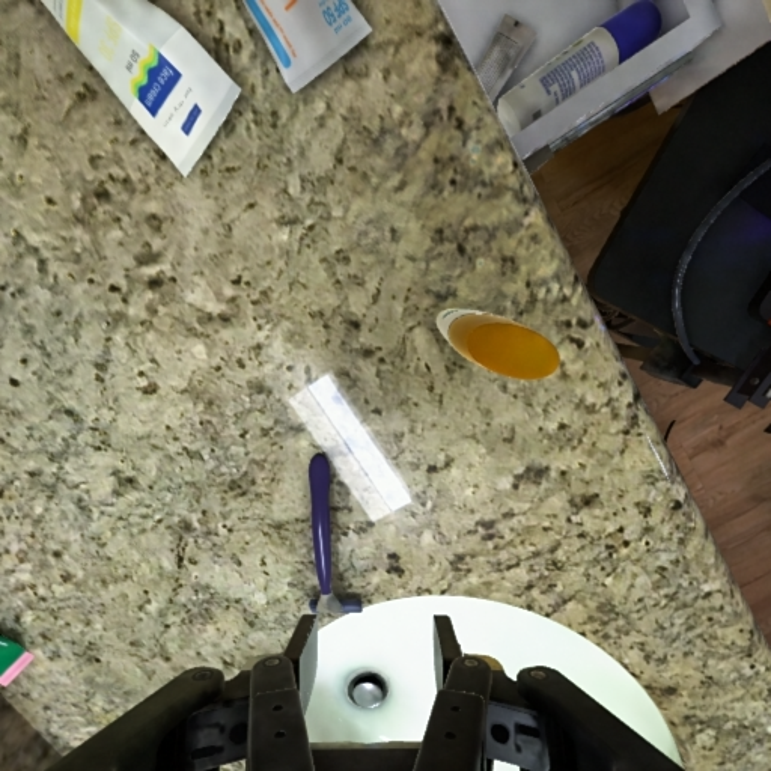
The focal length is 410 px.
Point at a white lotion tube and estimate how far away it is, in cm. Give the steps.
Location: (178, 88)
Edges: (112, 90), (183, 27)
Size in the image = √((183 − 112)² + (90 − 27)²) = 95 px
Actual size ≈ 5.4 cm
Depth = focal length × actual size ÷ size in the image = 410 × 5.4 ÷ 95 = 23.3 cm
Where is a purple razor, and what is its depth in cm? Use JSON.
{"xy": [319, 523], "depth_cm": 27.6}
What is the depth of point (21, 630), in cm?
32.5
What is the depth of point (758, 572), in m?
1.217
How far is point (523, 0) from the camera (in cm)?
33.2
